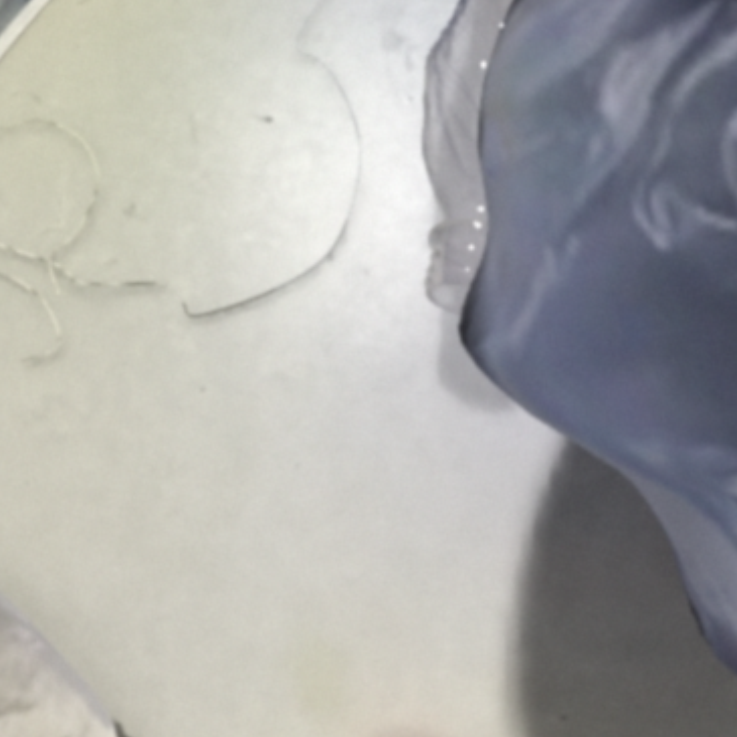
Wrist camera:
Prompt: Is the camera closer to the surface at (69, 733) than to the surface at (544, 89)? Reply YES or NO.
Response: NO

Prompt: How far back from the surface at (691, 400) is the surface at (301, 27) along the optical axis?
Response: 0.181 m

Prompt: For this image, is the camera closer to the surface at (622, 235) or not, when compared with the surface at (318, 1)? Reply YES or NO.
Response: YES

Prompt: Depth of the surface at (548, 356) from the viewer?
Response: 0.103 m

